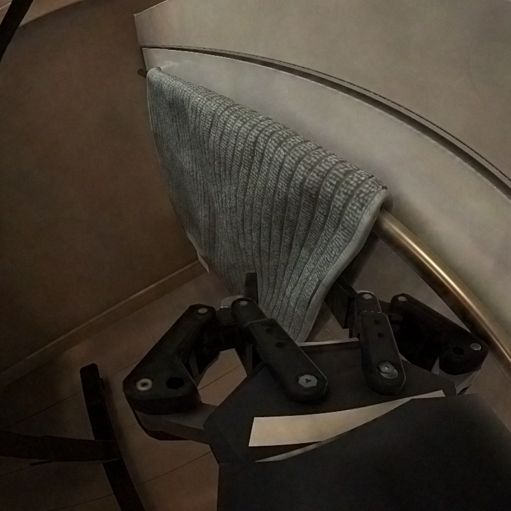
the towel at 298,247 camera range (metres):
0.166
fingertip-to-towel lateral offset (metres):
right by 0.005
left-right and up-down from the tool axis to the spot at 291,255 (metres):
right by 0.003 / up by 0.013
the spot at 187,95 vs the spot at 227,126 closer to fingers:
spot at 227,126
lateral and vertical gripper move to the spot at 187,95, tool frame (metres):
left by 0.082 / up by 0.147
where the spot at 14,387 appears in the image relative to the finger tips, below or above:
below
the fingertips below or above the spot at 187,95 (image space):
below
